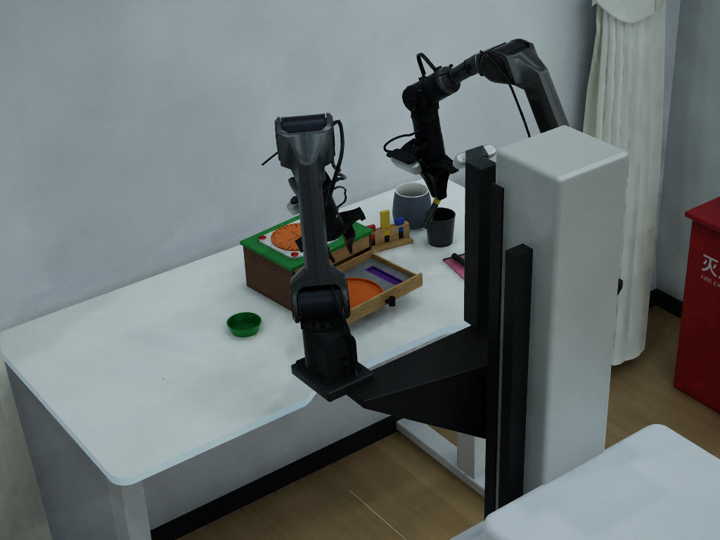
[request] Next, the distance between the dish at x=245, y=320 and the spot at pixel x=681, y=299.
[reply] The dish at x=245, y=320 and the spot at pixel x=681, y=299 sit about 1.81 m from each other.
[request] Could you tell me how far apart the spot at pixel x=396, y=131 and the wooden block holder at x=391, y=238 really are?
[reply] Taking depth into account, the spot at pixel x=396, y=131 and the wooden block holder at x=391, y=238 are 0.35 m apart.
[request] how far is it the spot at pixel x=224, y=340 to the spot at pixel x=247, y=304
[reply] Measured in 3D, the distance from the spot at pixel x=224, y=340 to the spot at pixel x=247, y=304 is 0.14 m.
